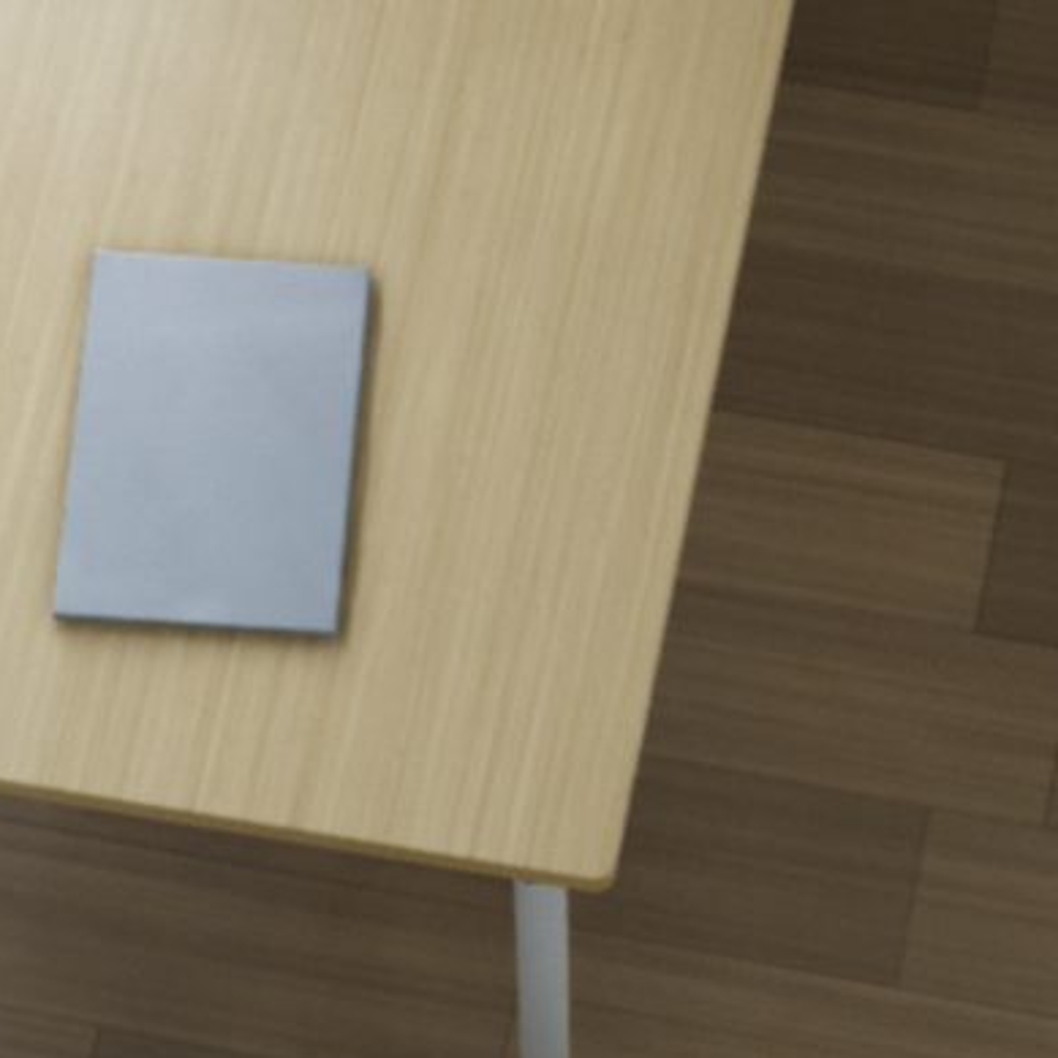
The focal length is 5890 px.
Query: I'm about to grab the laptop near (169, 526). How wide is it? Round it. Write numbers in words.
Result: Twenty-one centimetres
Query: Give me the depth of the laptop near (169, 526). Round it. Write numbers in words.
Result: Four hundred forty-four centimetres
